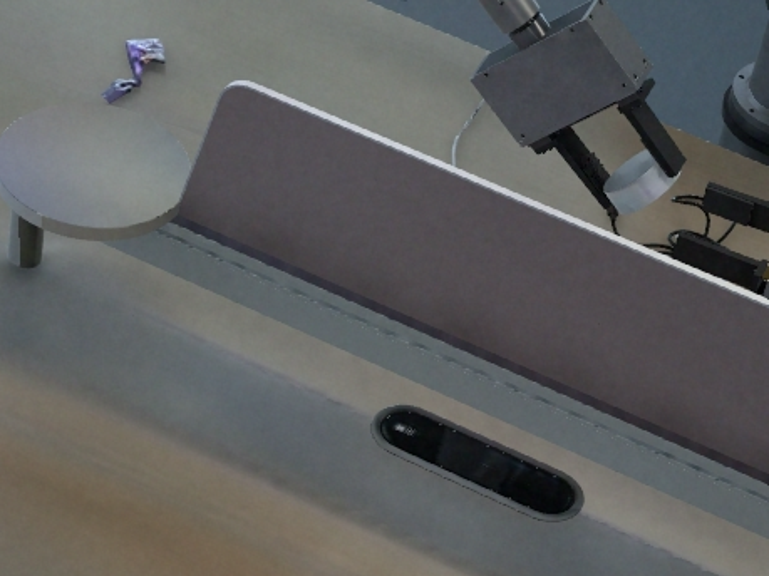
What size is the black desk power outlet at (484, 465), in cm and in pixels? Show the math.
Physical size ~ 21.5 cm
Edge pixels: (374, 417), (581, 509)
Size in pixels = sqrt((581 - 374)**2 + (509 - 417)**2) = 227 px
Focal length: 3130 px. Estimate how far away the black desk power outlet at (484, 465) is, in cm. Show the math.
Depth = focal length * physical size / size in pixels = 3130 * 21.5 / 227 = 296.5 cm
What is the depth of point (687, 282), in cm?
270.1
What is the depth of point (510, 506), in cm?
290.6
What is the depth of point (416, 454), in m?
2.94
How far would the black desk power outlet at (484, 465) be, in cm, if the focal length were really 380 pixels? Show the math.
Depth = focal length * physical size / size in pixels = 380 * 21.5 / 227 = 36.0 cm
